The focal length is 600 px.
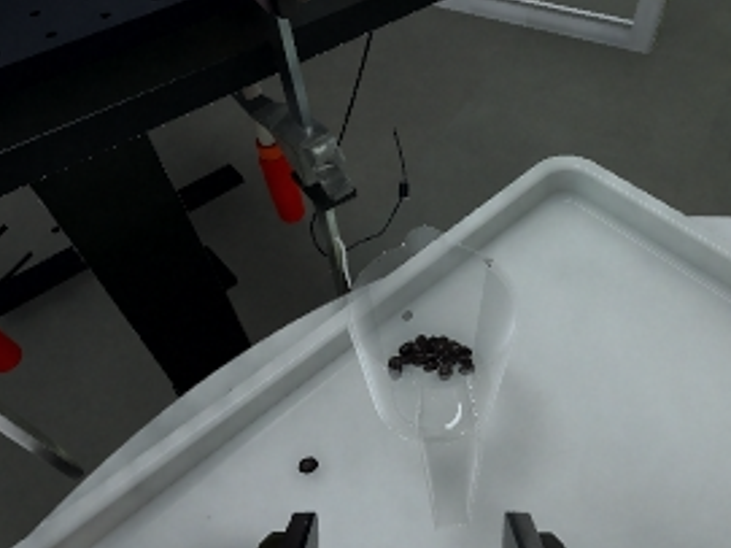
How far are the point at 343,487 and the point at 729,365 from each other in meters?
0.232

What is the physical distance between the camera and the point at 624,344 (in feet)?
1.154

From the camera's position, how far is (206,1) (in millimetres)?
303

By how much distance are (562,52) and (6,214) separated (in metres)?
1.624

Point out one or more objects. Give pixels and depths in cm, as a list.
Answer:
- clear plastic cup [378,309]: 32.2 cm

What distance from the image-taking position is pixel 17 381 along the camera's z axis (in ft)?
4.180

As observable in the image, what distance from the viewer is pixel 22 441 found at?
327 mm

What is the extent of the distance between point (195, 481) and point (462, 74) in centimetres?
168.1

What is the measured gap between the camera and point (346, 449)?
33.1cm

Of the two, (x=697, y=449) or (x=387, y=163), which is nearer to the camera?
(x=697, y=449)

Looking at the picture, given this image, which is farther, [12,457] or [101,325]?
[101,325]

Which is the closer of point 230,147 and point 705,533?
point 705,533

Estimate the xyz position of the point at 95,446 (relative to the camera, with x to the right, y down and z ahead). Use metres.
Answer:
(-0.498, 0.322, 1.162)

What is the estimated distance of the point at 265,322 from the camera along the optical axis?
4.261 feet

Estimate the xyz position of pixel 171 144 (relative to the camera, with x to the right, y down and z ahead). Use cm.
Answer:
(-53.2, -35.9, 171.9)

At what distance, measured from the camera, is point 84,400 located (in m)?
1.228

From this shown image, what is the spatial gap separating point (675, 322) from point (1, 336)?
0.410 metres

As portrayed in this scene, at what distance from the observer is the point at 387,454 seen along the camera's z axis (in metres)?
0.327
